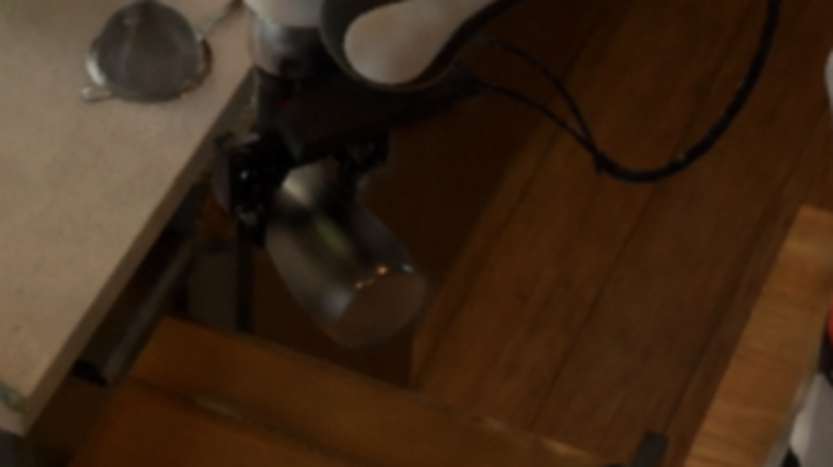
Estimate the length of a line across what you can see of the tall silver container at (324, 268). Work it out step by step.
Physical span ≈ 8.6 cm
Endpoints: (295, 298), (375, 218)
Apparent span = √((375 − 295)² + (298 − 218)²) = 113 px
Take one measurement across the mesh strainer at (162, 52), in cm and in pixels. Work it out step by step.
Physical span ≈ 8.1 cm
Endpoints: (161, 2), (164, 101)
Apparent span = √((164 − 161)² + (101 − 2)²) = 99 px
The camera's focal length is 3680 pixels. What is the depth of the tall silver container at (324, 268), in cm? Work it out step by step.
Distance = focal length × physical span / apparent span = 3680 × 8.6 / 113 = 280.1 cm
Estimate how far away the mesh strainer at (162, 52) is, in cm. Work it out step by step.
Distance = focal length × physical span / apparent span = 3680 × 8.1 / 99 = 301.1 cm
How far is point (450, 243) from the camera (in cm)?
400.5
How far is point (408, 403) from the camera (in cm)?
311.0
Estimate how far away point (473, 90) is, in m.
2.72
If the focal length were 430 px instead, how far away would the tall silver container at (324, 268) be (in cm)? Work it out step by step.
Distance = focal length × physical span / apparent span = 430 × 8.6 / 113 = 32.7 cm
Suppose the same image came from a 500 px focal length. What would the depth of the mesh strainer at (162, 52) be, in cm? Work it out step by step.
Distance = focal length × physical span / apparent span = 500 × 8.1 / 99 = 40.9 cm
